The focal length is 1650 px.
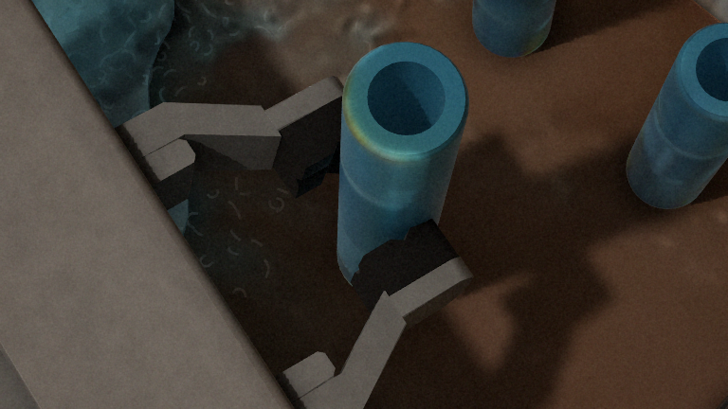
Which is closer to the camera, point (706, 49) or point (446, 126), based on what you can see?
point (446, 126)

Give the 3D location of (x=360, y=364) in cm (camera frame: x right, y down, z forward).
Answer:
(-0.1, 3.0, 31.0)

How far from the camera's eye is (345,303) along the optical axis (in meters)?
0.421

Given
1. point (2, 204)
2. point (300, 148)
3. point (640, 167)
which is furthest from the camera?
point (640, 167)

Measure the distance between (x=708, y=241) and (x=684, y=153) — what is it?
6.5 cm

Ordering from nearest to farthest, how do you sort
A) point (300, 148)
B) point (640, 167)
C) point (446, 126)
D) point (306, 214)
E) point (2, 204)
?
point (446, 126) < point (2, 204) < point (300, 148) < point (640, 167) < point (306, 214)

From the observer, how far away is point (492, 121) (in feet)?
1.404

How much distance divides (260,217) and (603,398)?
0.324 feet

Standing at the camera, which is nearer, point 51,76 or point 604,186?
point 51,76

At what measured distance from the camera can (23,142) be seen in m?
0.306

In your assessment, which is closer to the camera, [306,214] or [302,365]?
[302,365]

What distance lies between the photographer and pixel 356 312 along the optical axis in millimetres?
421

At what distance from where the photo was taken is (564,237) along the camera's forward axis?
1.383 feet

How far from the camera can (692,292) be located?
0.417 m

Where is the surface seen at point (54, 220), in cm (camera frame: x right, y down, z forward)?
(-5.7, 0.3, 30.2)

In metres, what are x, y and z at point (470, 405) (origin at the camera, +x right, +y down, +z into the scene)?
(0.027, 0.051, 0.415)

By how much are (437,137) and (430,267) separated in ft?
0.162

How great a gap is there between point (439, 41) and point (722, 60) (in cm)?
10.5

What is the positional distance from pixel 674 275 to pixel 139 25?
0.152m

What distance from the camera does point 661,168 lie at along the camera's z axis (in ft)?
1.257

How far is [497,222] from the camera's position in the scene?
1.388 ft

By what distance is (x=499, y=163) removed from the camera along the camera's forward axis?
0.426m

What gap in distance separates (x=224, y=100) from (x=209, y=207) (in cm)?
2.9
